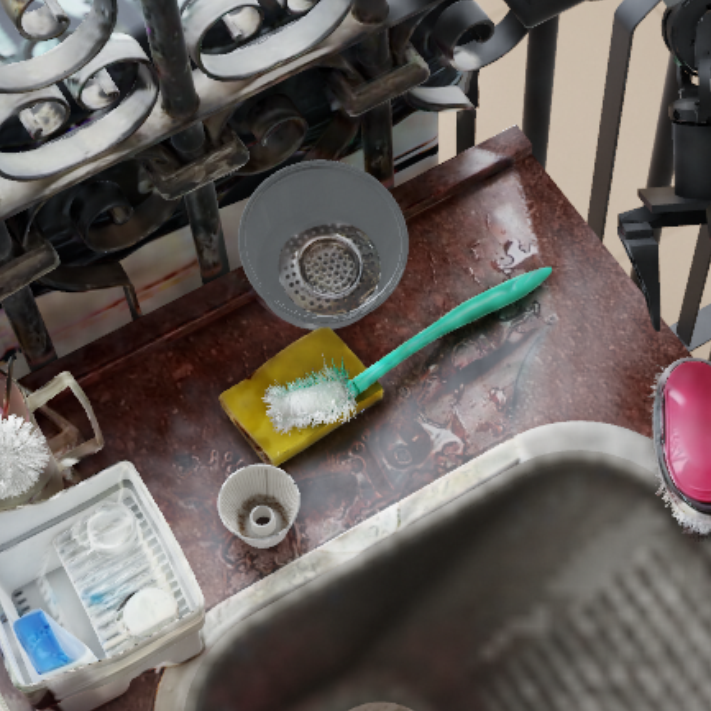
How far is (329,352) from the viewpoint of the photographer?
142.3 centimetres

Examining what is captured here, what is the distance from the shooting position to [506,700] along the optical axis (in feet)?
4.88

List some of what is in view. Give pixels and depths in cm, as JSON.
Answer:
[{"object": "white soap caddy", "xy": [33, 565], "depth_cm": 134.2}, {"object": "strainer", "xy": [321, 252], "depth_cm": 140.4}, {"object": "white plastic filter cup", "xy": [273, 501], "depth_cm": 138.4}]

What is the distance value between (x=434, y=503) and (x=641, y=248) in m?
0.26

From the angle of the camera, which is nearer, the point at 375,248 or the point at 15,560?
the point at 15,560

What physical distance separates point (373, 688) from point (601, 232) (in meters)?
0.56

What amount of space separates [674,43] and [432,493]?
38.7 centimetres

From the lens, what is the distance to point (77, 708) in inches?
50.85

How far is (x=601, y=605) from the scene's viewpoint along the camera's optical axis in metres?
1.44

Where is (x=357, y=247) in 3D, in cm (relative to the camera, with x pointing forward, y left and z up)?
(140.9, -0.1, 8.5)

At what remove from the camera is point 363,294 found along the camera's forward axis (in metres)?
1.40

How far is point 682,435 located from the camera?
1.36 metres

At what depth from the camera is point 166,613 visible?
4.207 feet

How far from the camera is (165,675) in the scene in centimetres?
132.8

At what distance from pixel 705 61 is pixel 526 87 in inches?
12.74

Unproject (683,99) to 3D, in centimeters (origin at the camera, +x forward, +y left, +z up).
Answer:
(132.2, -24.2, 18.9)

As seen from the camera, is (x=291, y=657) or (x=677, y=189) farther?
(x=291, y=657)
